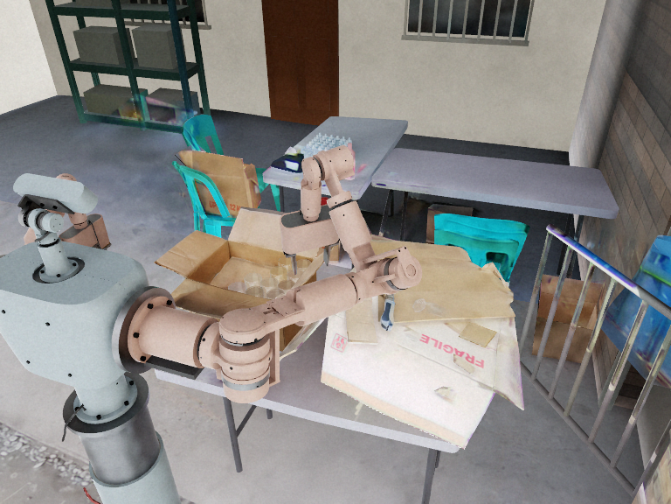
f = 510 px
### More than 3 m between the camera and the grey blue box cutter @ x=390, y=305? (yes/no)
no

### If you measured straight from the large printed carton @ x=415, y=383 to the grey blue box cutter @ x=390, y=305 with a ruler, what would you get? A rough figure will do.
0.23 m

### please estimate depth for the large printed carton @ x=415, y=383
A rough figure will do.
1.31 m

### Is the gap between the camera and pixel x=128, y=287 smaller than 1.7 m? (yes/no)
yes

